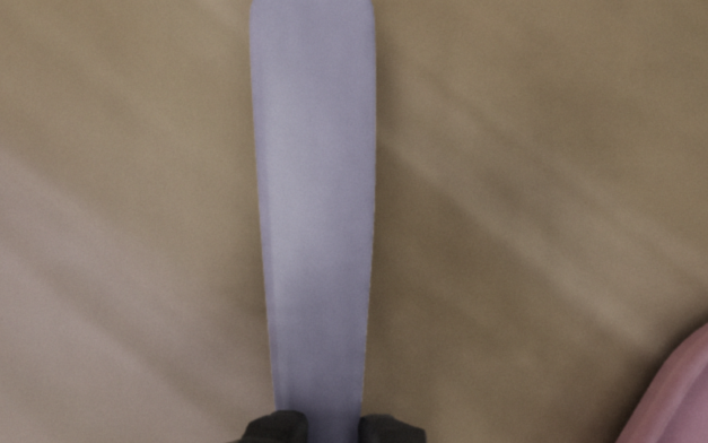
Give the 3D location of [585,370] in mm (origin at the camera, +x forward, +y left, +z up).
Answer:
(165, -52, -33)

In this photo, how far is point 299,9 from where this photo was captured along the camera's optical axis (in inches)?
4.48

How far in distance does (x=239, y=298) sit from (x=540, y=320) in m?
0.067

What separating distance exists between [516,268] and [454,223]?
1.7 cm

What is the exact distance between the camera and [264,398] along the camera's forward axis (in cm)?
16.2

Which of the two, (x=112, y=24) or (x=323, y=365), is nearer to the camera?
(x=323, y=365)

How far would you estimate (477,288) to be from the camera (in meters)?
0.164

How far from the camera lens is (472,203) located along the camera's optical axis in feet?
0.538

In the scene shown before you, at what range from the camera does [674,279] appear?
0.545 feet

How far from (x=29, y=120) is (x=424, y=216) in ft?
0.290

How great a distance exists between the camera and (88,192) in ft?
0.525

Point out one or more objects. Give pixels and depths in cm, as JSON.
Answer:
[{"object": "light purple plastic knife", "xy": [311, 345], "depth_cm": 11.4}]

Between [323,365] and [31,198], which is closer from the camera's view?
[323,365]

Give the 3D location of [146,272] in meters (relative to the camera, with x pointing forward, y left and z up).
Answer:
(0.161, 0.045, -0.011)

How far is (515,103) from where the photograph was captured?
0.540 feet

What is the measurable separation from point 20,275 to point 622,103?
0.138 meters

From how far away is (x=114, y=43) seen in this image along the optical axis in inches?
6.32
